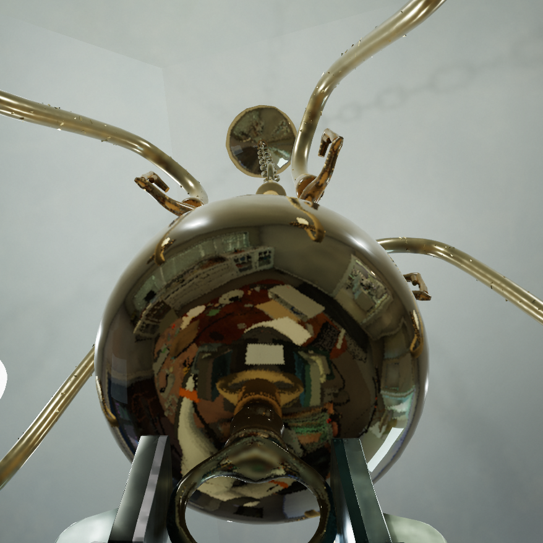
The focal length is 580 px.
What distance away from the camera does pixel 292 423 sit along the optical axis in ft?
0.58

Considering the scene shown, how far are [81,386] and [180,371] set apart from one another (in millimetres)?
169

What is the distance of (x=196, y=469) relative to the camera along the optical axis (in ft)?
0.50

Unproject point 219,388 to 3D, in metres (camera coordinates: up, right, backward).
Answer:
(-0.035, -0.015, -0.173)

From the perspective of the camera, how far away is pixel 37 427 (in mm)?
285

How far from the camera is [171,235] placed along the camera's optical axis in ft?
0.61

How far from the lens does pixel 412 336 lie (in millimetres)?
185

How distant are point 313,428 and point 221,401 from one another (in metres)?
0.03

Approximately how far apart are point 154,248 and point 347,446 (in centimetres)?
8.6

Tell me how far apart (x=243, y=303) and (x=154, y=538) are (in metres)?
0.07

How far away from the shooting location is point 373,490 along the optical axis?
12.8 cm

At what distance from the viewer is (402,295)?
0.19 m

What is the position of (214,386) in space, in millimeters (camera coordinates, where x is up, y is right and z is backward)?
(-34, -17, -173)

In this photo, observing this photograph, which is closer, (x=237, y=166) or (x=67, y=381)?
(x=67, y=381)

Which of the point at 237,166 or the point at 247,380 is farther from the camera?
the point at 237,166

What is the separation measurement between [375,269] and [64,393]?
19.9 centimetres

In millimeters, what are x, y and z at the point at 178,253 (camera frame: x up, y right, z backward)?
(6, -29, -178)

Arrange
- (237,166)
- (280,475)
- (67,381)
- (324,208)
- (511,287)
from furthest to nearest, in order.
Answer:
(237,166) > (67,381) > (511,287) > (324,208) > (280,475)

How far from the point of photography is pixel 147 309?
0.18 m

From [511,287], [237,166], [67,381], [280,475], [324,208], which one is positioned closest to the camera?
[280,475]

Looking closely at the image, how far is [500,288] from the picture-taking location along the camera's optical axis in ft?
0.97

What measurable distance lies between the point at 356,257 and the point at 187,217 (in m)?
0.06

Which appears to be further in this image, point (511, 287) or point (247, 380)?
point (511, 287)
